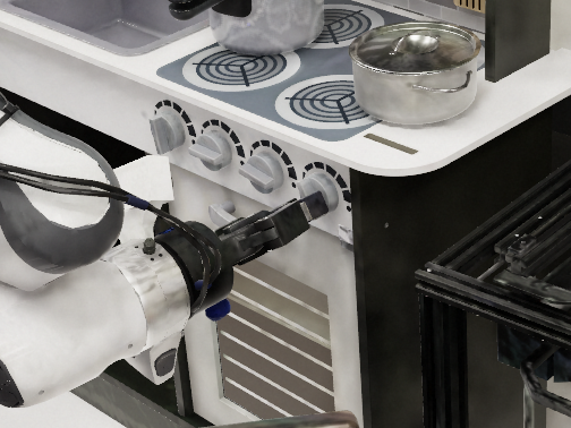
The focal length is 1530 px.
**Can you tell how far the hob knob at (211, 157) is from the camera?
A) 1.9 ft B) 3.0 ft C) 4.9 ft**
C

**The point at (57, 5) vs the point at (442, 238): is the first one farther from the camera?
A) No B) Yes**
B

**The silver pot lid at (376, 45) is how far from the camera?
A) 8.1 ft B) 4.6 ft**
B

**What's the depth of the point at (245, 122) in this frame?
A) 4.7 ft B) 2.3 ft**
A

**What's the range from the camera to the point at (409, 66)?
A) 4.5 ft B) 3.0 ft**
A

**How far back from the lens is the point at (383, 400)?
A) 2.9 ft B) 4.9 ft C) 8.4 ft D) 1.7 ft**
B

**Compute the norm of the vector from the point at (245, 122) to the hob knob at (211, 157).
A) 0.1 ft B) 0.2 ft**
B

**Is it more than 6.4 ft from the camera to the point at (82, 150)?
A) Yes B) No**
B

